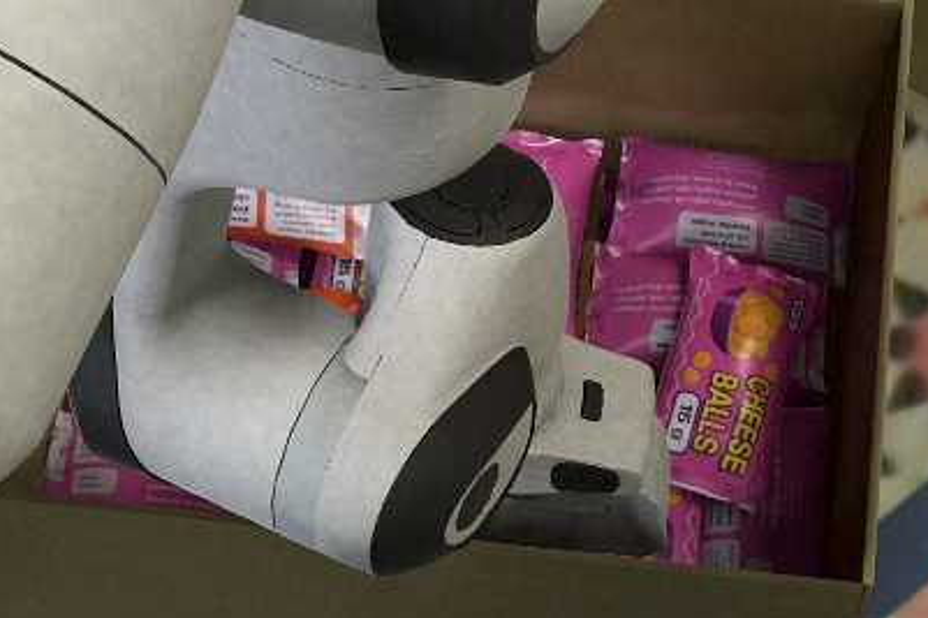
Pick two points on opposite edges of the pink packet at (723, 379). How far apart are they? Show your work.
Real size ≈ 12.9 cm
Endpoints: (692, 490), (756, 266)
Size in the image = sqrt((756 - 692)^2 + (490 - 266)^2) = 233 px
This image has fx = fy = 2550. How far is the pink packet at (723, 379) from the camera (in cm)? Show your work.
Depth = focal length * real size / size in the image = 2550 * 12.9 / 233 = 141.2 cm
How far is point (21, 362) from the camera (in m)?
0.56
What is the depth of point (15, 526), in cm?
114.7
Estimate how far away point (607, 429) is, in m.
1.15
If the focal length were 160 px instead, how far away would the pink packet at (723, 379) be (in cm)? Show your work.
Depth = focal length * real size / size in the image = 160 * 12.9 / 233 = 8.9 cm
